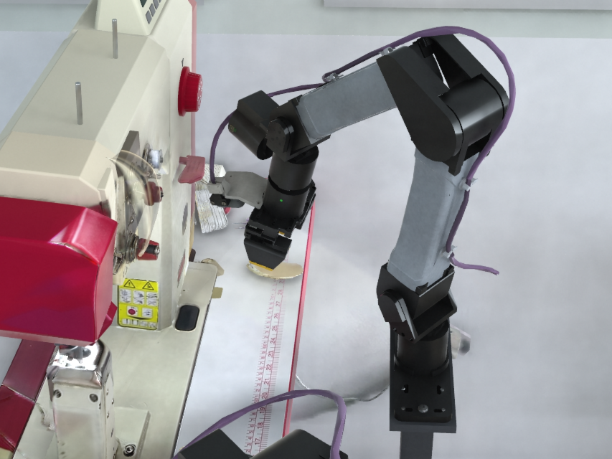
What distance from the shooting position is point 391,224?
1.669 m

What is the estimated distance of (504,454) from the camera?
6.528ft

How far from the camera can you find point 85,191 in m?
0.838

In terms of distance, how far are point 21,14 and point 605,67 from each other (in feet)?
2.954

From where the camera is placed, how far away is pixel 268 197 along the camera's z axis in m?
1.273

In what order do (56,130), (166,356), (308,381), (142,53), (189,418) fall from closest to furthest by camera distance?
(56,130)
(142,53)
(189,418)
(166,356)
(308,381)

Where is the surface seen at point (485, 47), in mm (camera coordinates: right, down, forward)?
(273, -277, 1463)

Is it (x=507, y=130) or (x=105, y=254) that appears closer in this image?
(x=105, y=254)

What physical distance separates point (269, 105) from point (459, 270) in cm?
62.0

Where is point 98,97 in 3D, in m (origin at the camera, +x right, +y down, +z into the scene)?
(-0.202, -0.129, 0.945)

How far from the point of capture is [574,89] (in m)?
1.492

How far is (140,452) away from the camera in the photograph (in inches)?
44.87

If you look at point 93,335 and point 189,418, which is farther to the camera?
point 189,418

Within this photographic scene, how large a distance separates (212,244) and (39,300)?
0.655m

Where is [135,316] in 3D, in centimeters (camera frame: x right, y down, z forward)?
(-22.8, 11.7, 129.4)

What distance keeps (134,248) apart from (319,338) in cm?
94.1

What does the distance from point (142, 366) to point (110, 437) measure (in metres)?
0.183

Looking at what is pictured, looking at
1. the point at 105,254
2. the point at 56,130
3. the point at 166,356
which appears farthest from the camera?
the point at 166,356

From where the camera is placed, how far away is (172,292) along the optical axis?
1292 mm

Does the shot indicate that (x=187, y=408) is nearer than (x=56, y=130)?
No

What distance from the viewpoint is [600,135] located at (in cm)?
153.6

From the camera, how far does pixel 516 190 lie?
160.9 centimetres

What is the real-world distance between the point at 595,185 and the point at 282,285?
0.571 meters
